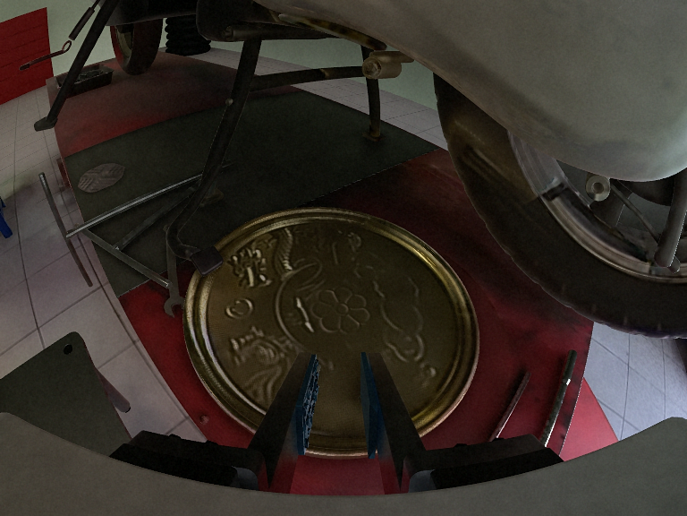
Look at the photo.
The range from the camera to the metal wrench at x=173, y=275 is 277 millimetres.
The distance from the camera to the spot at x=253, y=107 exceeds that to the spot at x=538, y=189 by 387 millimetres.
The direct distance between the spot at x=323, y=240 and the metal wrench at x=173, y=275 works out to 158 millimetres.
From where the picture was taken, the spot at x=301, y=453 is about 87 millimetres away.
The depth of the spot at x=477, y=168 is 264 millimetres.
Of the spot at x=64, y=391 and the spot at x=292, y=33, the more remote from the camera is the spot at x=292, y=33.
The distance separating the spot at x=477, y=168 and the spot at x=538, y=189 is roughly 59 millimetres.
